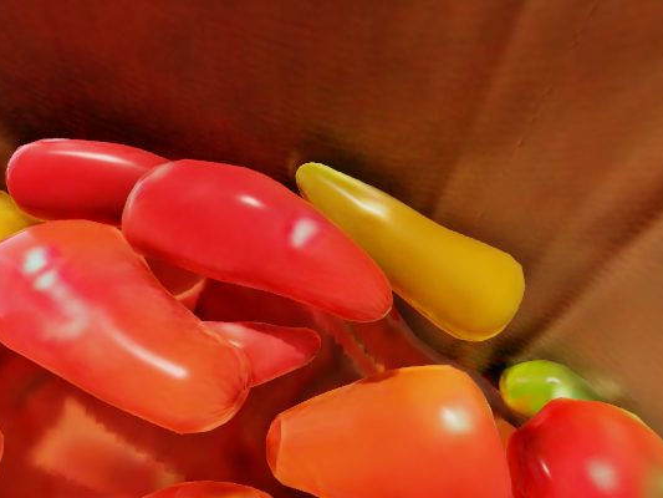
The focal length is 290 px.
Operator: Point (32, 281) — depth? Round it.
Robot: 0.07 m
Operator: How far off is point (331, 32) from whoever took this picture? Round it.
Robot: 0.09 m
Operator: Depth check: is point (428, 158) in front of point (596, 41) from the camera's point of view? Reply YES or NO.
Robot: NO
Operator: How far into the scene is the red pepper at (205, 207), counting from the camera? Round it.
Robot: 0.07 m
